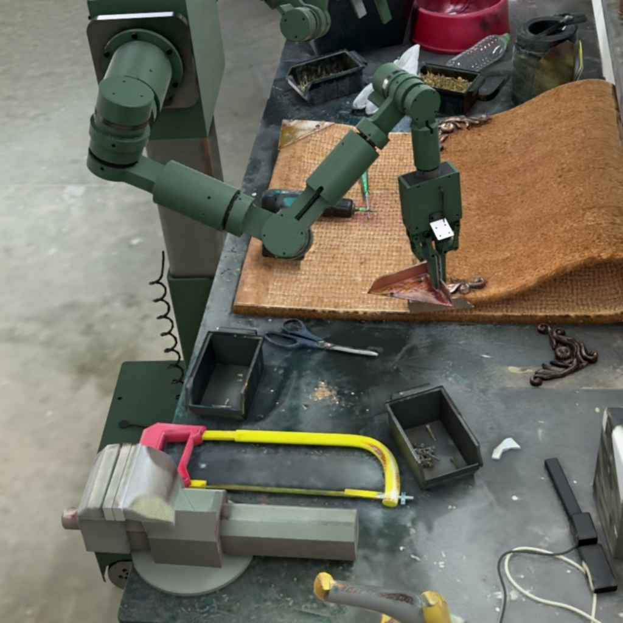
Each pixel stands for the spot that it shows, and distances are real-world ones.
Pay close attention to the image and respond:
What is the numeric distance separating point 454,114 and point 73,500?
1.50 m

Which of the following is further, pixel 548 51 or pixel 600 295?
pixel 548 51

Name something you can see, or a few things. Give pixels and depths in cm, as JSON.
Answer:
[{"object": "small black box", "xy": [446, 420], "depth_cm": 183.6}, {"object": "reddish-brown triangular sheet", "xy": [404, 287], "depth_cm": 196.4}, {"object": "clear plastic bottle", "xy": [481, 56], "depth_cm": 273.8}, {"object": "grey bench vice", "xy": [173, 564], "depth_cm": 166.5}]

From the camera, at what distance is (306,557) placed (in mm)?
1643

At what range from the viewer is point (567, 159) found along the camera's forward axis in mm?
2183

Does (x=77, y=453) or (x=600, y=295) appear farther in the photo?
(x=77, y=453)

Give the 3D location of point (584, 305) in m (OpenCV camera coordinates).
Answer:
(0.493, -0.010, 2.031)

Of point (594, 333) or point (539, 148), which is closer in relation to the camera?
point (594, 333)

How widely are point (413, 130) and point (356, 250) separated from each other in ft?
1.65

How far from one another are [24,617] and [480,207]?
5.185ft

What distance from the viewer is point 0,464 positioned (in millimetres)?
3275

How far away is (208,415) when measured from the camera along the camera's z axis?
6.261 feet

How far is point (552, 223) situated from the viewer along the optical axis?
205.0 cm

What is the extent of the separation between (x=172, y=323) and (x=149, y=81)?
866 millimetres

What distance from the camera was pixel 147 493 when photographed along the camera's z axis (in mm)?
1606

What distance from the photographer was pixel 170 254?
7.932 feet

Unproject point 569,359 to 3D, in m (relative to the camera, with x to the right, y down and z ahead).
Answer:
(0.448, 0.084, 1.948)

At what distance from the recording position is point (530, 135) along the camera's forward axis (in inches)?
91.82
